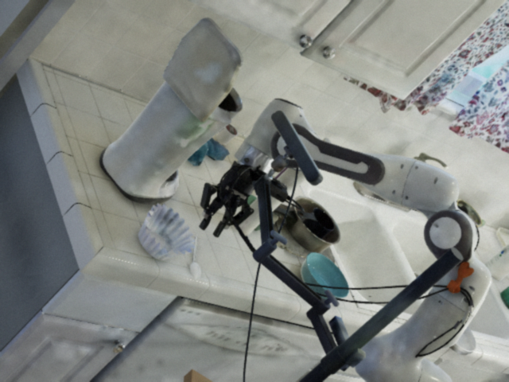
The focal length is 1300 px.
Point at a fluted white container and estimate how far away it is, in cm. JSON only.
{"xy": [165, 239], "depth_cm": 299.2}
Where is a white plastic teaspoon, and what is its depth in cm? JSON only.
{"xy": [196, 273], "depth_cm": 298.2}
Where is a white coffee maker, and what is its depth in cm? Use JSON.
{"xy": [211, 92], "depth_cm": 276.6}
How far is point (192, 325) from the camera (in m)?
3.098
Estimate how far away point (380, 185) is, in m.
2.860
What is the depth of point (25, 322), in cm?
291.5
